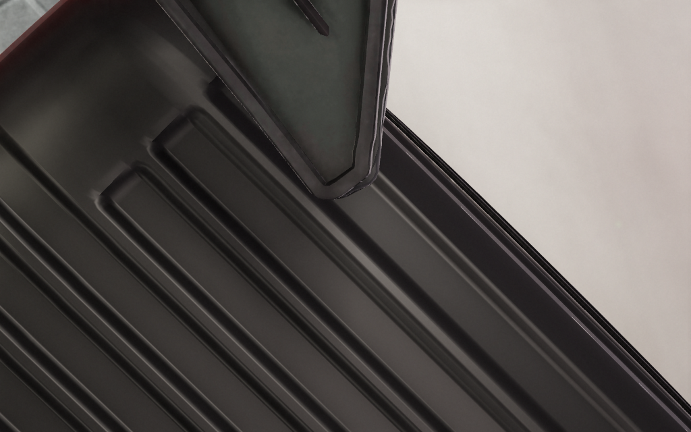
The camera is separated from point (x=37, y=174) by 36.6 centimetres.
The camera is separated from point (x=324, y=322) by 37.0 centimetres.
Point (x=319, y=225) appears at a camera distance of 37.0 centimetres.
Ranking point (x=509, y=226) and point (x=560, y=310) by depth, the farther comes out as point (x=509, y=226).
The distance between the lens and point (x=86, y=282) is 36.7 centimetres.
